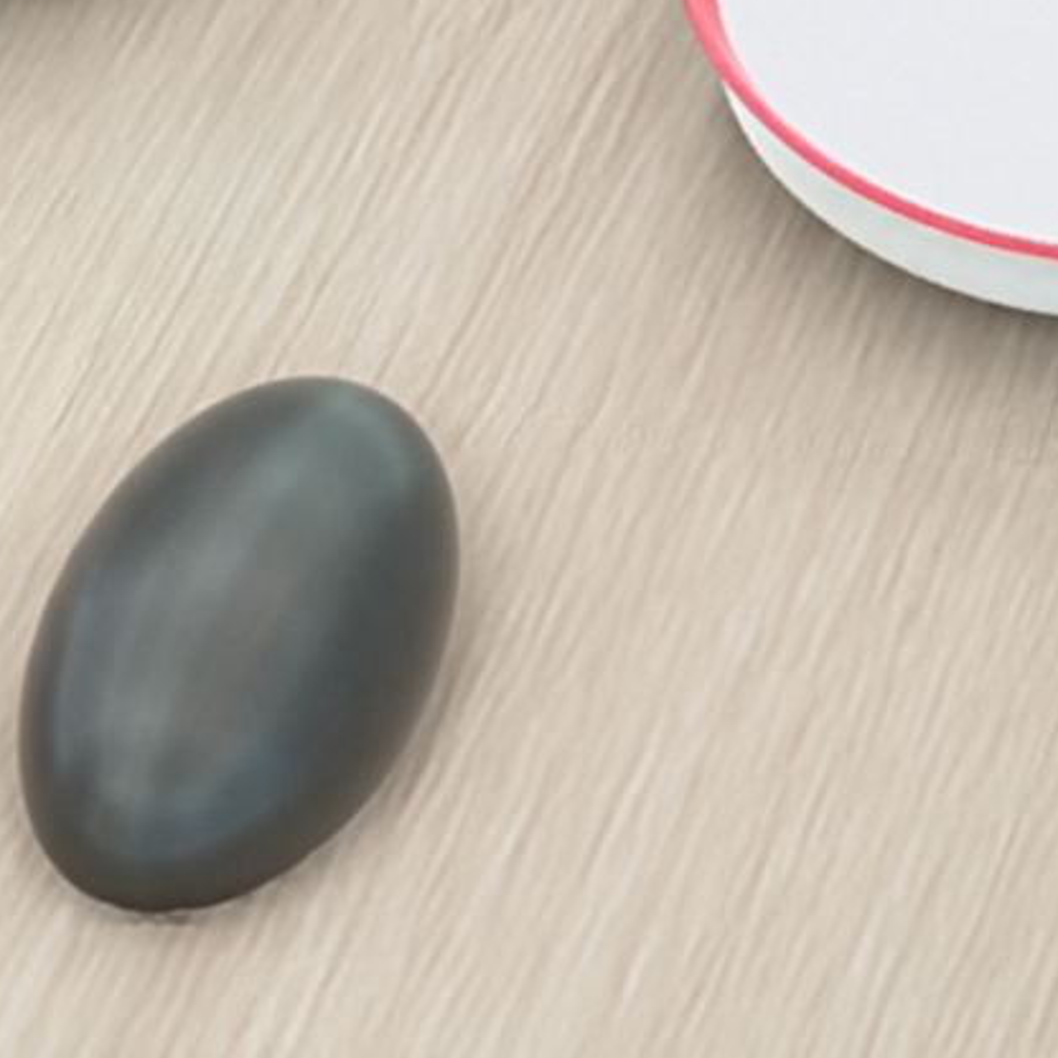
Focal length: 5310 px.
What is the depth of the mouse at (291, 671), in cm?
83.3
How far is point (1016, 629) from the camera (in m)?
0.86
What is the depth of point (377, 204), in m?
0.93
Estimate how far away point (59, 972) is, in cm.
80.2
